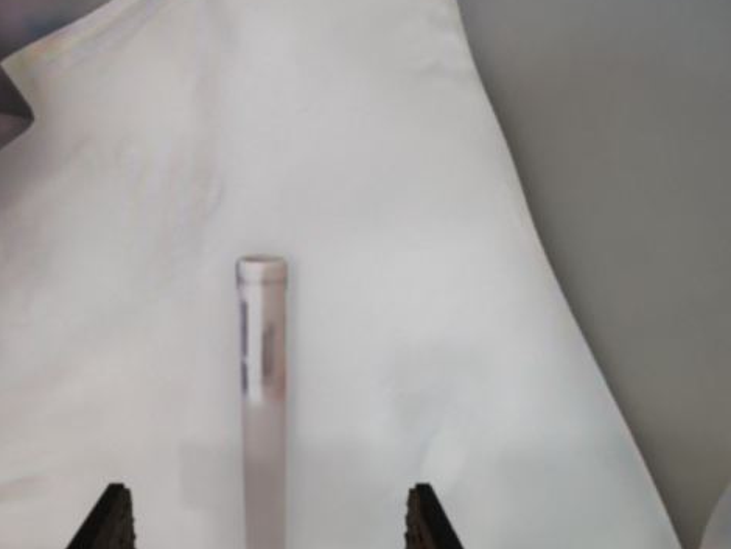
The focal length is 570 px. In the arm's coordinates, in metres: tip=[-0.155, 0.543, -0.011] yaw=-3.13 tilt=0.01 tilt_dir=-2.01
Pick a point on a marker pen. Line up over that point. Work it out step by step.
Marker pen: pixel (268, 426)
Spot straight below the gripper: (272, 485)
Error right in the picture ≈ -0.002 m
Error up in the picture ≈ 0.021 m
Picture right, in the arm's axes = (cos(yaw), sin(yaw)) = (cos(-3.13), sin(-3.13)) = (-1.000, -0.012)
Picture up, in the arm's axes = (-sin(yaw), cos(yaw)) = (0.012, -1.000)
Move = error right · picture right + error up · picture up = -0.002 · (-1.000, -0.012) + 0.021 · (0.012, -1.000) = (0.002, -0.021) m
Target = tip + move = (-0.155, 0.543) + (0.002, -0.021) = (-0.153, 0.522) m
Distance to move = √(0.002² + (-0.021)²) = 0.021 m
Lined up before the move (within 0.02 m)? 0.021 ≥ 0.02, so no
